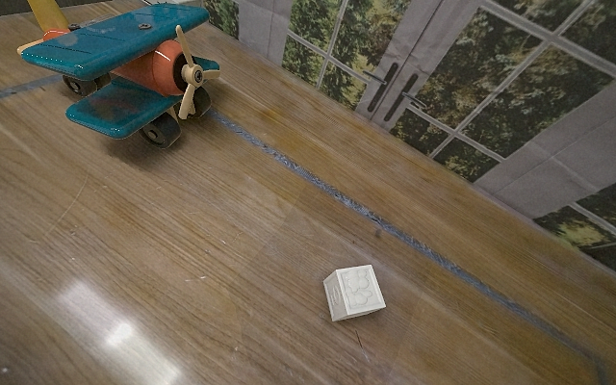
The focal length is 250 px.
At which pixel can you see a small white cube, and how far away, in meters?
[341,292], 0.300 meters

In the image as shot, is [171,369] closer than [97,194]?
Yes

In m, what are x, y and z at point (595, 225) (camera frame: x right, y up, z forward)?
(0.601, -0.069, 0.513)

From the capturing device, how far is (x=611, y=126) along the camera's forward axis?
0.413 m

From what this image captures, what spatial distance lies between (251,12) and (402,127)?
1.542ft

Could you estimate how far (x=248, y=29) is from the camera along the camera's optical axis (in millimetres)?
646

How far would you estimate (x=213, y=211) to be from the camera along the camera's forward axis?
37.3cm

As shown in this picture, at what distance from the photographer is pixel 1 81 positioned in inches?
15.79

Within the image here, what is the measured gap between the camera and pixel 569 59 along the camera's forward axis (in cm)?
38.3

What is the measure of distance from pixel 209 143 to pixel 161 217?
0.159 meters

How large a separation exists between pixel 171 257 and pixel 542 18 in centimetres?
63.6

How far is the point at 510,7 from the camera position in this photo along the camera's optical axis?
37.8 cm

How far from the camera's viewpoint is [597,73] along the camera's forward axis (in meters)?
0.380

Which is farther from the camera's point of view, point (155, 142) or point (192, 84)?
point (155, 142)

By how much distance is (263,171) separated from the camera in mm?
441

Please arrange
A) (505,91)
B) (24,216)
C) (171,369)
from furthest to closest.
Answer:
1. (505,91)
2. (24,216)
3. (171,369)

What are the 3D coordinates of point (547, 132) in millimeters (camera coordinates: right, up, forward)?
(453, 114, 464)

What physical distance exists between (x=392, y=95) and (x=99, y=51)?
511 mm
